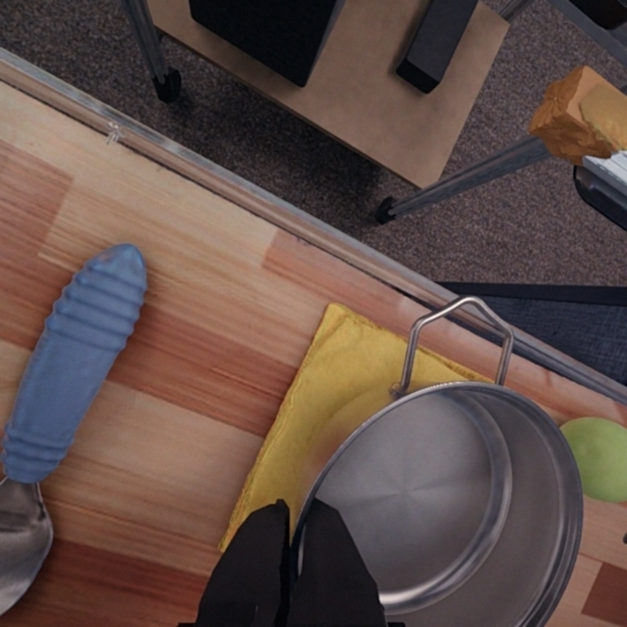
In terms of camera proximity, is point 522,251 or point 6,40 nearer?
point 6,40

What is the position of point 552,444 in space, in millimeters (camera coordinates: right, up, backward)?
(78, -43, -118)

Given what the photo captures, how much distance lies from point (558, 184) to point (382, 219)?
44.3 cm

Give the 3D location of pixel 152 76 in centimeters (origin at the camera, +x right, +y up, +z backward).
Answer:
(-23.4, 34.5, -52.2)

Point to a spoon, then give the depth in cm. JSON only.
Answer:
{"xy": [94, 323], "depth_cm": 11.3}

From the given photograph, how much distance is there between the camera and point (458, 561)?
14.4 cm

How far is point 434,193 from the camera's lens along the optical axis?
0.48 m

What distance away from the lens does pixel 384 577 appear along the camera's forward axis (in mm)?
137

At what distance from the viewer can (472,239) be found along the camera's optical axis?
2.451 ft

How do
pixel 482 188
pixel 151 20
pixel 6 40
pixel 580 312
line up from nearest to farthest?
pixel 580 312 < pixel 151 20 < pixel 6 40 < pixel 482 188

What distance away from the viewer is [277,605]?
75 millimetres

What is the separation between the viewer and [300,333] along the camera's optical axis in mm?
143

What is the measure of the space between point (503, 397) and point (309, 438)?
0.232 ft

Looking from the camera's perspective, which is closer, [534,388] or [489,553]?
[489,553]

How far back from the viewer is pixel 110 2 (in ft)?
1.88

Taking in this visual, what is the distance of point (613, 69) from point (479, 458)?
105.9 centimetres

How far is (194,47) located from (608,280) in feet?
3.12

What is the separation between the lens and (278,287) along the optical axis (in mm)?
139
